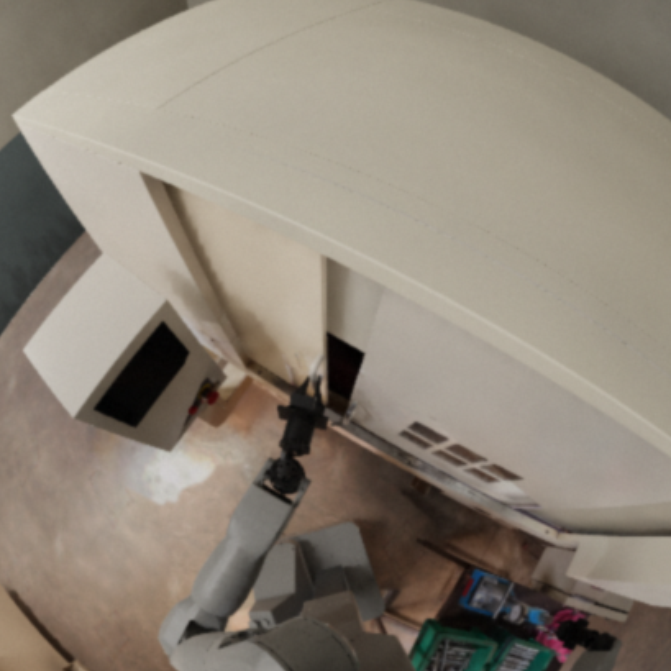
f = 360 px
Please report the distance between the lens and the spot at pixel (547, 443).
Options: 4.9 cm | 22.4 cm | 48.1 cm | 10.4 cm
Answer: 48.1 cm
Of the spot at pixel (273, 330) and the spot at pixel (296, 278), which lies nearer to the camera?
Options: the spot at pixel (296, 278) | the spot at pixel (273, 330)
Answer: the spot at pixel (296, 278)
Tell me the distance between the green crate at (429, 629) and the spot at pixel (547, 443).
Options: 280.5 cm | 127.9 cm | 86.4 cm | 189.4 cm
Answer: 86.4 cm
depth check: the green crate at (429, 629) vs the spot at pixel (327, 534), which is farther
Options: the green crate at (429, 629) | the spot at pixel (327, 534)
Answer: the spot at pixel (327, 534)
